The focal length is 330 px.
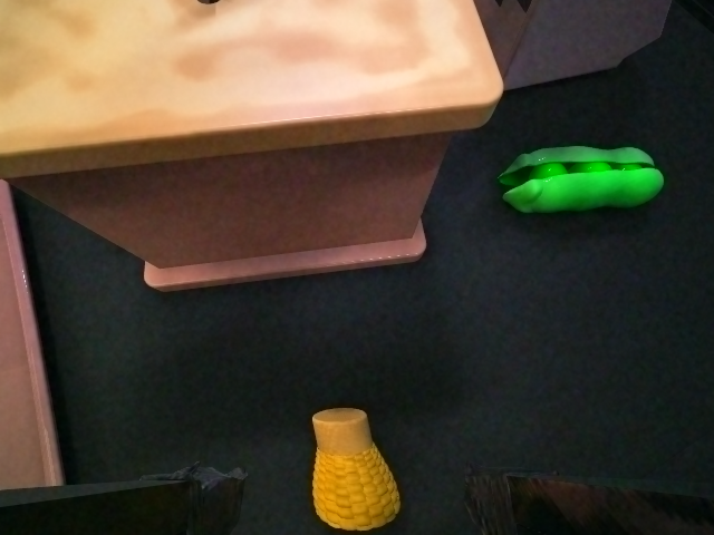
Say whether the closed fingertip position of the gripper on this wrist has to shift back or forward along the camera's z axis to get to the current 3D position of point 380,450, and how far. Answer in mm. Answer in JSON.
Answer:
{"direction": "forward", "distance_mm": 51}

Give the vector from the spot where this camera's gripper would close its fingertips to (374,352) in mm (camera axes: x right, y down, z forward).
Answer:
(10, -22, 66)

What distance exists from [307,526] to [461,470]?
72 mm

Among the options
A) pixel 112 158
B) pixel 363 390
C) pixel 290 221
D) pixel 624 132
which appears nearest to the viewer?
pixel 112 158

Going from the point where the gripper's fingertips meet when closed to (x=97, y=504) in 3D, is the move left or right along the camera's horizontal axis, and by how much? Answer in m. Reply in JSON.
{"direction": "left", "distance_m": 0.038}

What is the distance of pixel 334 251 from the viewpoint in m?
0.172

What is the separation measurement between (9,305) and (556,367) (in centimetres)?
28.2

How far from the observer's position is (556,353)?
0.546 ft

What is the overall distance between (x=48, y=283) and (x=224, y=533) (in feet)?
0.569

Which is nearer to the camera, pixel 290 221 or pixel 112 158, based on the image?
pixel 112 158

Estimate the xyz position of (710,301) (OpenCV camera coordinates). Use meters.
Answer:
(0.188, 0.018, 0.175)

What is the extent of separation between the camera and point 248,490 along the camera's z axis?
0.482 feet

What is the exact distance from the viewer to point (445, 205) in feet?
0.638

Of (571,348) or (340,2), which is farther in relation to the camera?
(571,348)

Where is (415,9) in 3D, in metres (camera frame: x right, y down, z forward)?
(0.016, -0.070, 0.090)

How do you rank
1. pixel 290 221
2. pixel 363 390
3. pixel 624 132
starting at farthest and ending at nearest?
1. pixel 624 132
2. pixel 363 390
3. pixel 290 221

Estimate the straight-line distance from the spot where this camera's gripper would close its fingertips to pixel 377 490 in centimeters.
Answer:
2.5

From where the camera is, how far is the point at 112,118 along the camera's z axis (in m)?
0.078

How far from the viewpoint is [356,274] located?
180mm

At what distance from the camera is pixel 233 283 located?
0.581ft

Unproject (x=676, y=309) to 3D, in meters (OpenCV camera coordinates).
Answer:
(0.169, 0.022, 0.174)

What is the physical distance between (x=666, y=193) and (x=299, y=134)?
23.1cm

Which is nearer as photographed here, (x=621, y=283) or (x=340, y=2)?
(x=340, y=2)

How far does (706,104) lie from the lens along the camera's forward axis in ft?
0.721

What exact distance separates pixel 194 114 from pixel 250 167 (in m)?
0.026

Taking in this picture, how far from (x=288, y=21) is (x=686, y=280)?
229mm

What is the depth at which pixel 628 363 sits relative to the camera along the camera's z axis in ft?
0.541
